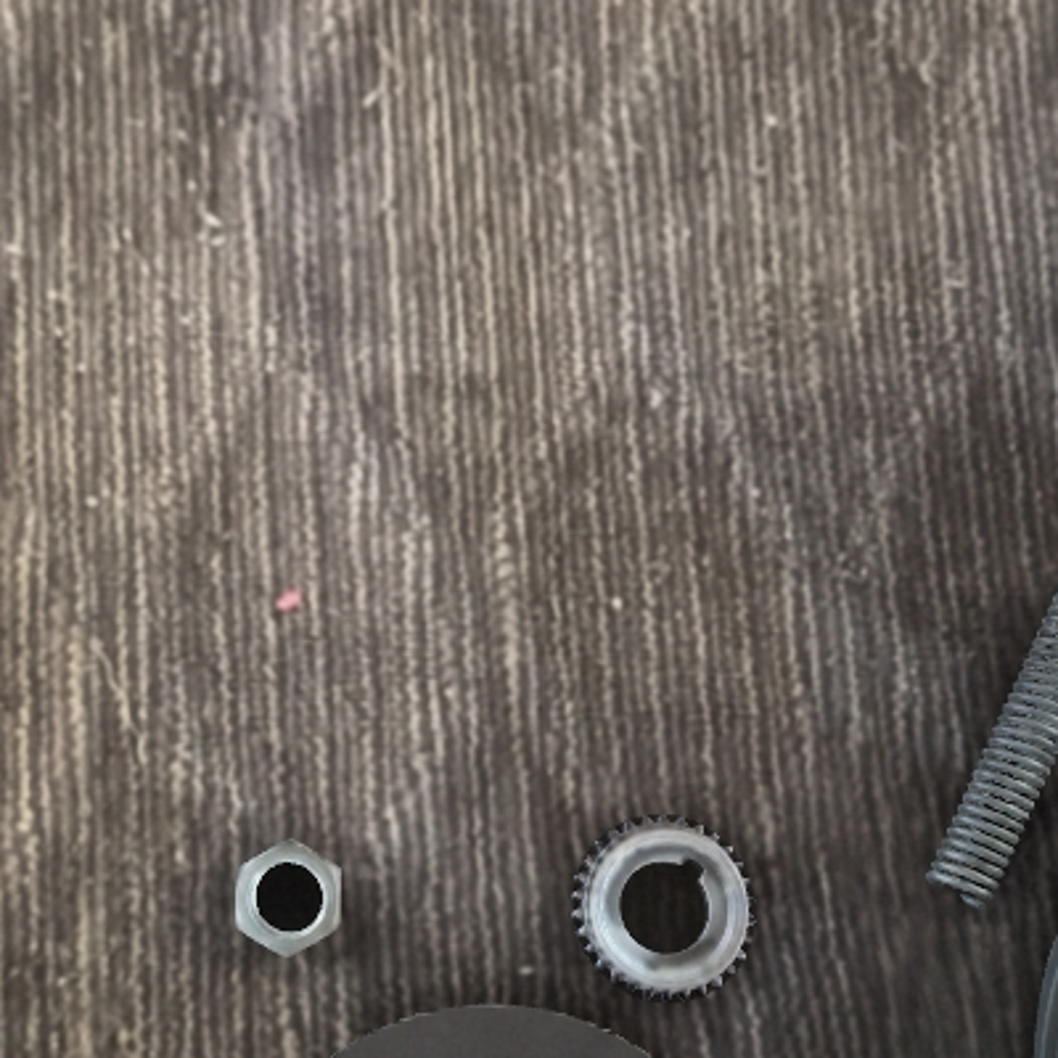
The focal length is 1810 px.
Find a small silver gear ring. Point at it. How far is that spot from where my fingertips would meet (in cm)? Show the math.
Where the fingertips would meet: pixel (481, 880), depth ≈ 12.1 cm
Small silver gear ring: pixel (630, 884), depth ≈ 33.8 cm
Ahead = object depth - fingertip depth = 33.8 - 12.1 = 21.7 cm
Right of the fingertips ≈ 4.1 cm
Down from the fingertips ≈ 4.3 cm
Total distance = sqrt(ahead^2 + right^2 + down^2) = sqrt(21.7^2 + 4.1^2 + 4.3^2) = 22.5 cm
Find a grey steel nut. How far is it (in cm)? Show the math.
Location: (294, 913)
Opposite edges: (288, 841), (288, 956)
Span in pixels = 956 - 841 = 115 px
True span ≈ 2.1 cm
Depth = focal length * true span / span in pixels = 1810 * 2.1 / 115 = 33.1 cm
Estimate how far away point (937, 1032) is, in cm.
33.3
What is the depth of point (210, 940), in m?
0.34
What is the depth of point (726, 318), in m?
0.36
